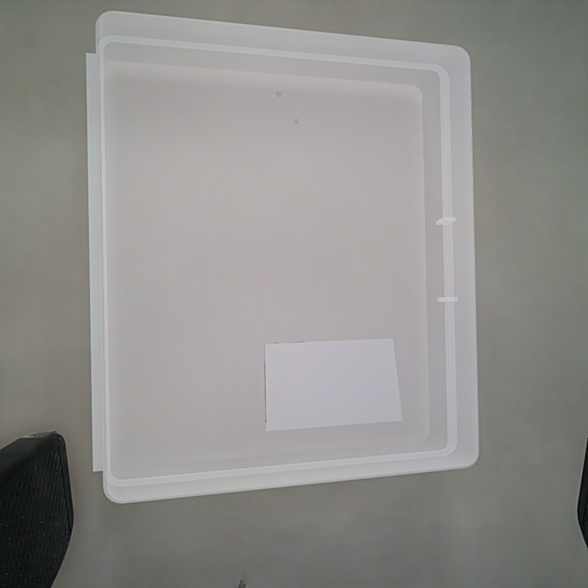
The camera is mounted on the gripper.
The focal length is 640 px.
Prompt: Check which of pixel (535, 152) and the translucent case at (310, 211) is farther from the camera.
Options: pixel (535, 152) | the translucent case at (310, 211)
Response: pixel (535, 152)

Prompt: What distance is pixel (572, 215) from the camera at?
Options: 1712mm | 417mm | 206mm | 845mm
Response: 206mm

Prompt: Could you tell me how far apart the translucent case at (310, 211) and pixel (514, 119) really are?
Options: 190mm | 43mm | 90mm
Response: 90mm

